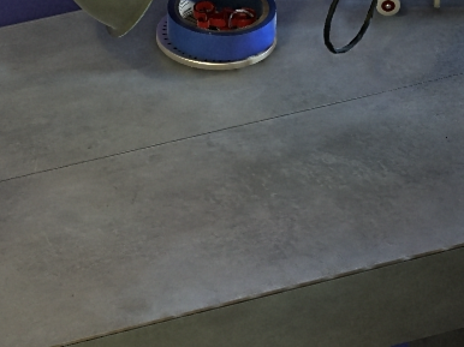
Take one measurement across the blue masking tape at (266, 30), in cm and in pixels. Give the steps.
Physical span ≈ 9.3 cm
Opposite edges: (167, 19), (276, 19)
Span in pixels = 276 - 167 = 109 px
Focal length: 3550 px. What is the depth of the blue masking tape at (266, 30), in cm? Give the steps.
Depth = focal length * physical span / span in pixels = 3550 * 9.3 / 109 = 302.9 cm
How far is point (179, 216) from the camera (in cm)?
283.5
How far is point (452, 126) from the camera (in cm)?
294.3
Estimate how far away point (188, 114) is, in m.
2.962
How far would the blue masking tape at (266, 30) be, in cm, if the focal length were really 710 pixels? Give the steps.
Depth = focal length * physical span / span in pixels = 710 * 9.3 / 109 = 60.6 cm
